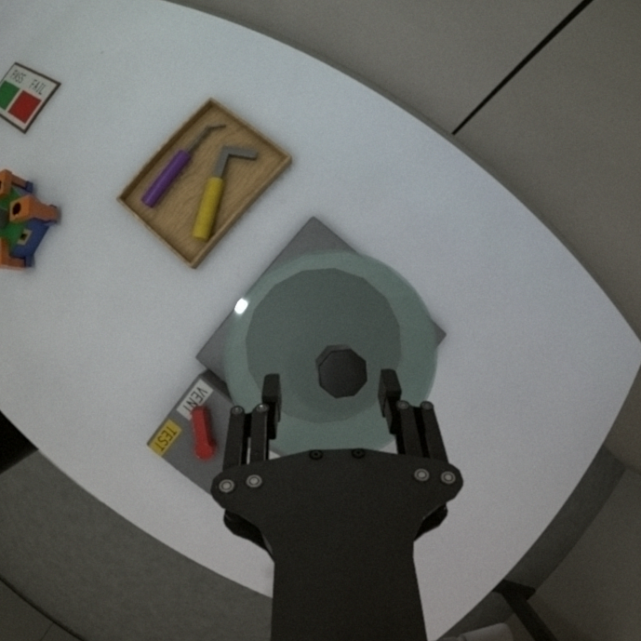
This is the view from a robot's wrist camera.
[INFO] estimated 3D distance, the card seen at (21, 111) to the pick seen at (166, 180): 12 in
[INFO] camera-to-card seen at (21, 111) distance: 12 in
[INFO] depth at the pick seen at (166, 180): 12 in
